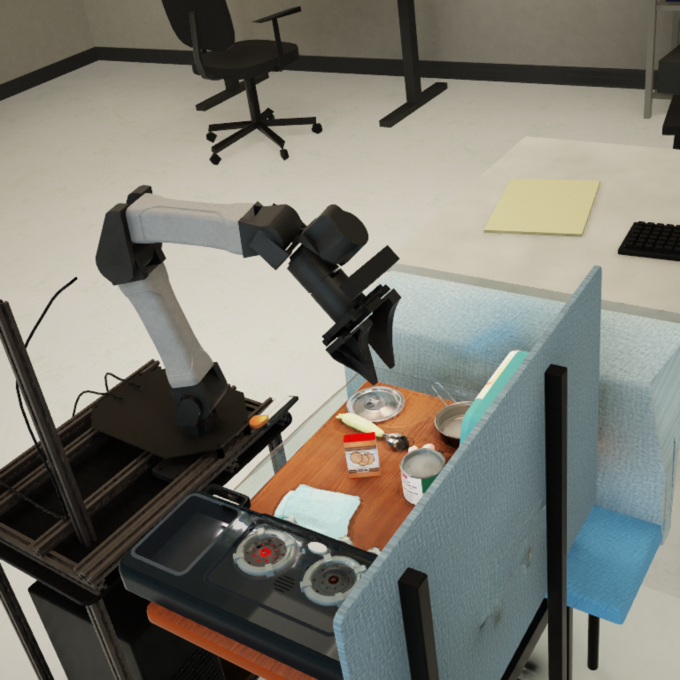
The computer keyboard at 645,242 is at a depth of 1.82 meters.
Between the saucepan at 447,427 and the spot at pixel 458,609, the one closer to the camera is the spot at pixel 458,609.
Relative to the camera, the utensil at 396,442 sits at a depth of 1.44 meters.
Of the silver metal pot lid at 374,397 and the spot at pixel 328,286, the one in front from the camera's view is the spot at pixel 328,286.
